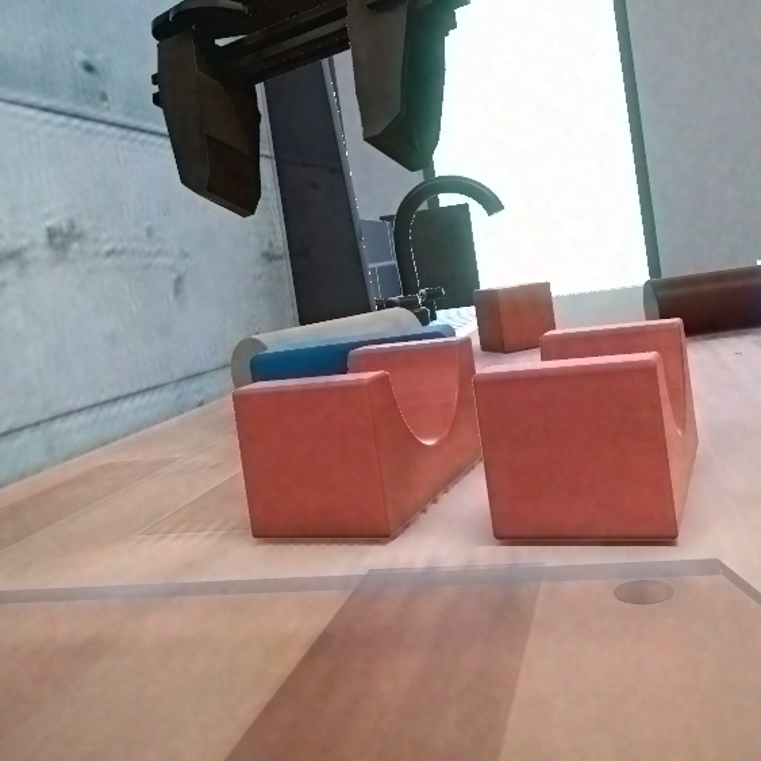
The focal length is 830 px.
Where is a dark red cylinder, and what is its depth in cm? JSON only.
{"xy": [727, 304], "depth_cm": 34.6}
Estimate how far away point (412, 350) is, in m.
0.198
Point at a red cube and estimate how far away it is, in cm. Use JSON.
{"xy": [518, 315], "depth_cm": 39.4}
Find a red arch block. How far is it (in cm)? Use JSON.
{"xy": [356, 471], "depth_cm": 15.0}
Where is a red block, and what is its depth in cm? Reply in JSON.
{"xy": [588, 446], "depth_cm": 13.2}
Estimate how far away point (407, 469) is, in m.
0.159
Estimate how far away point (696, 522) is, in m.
0.138
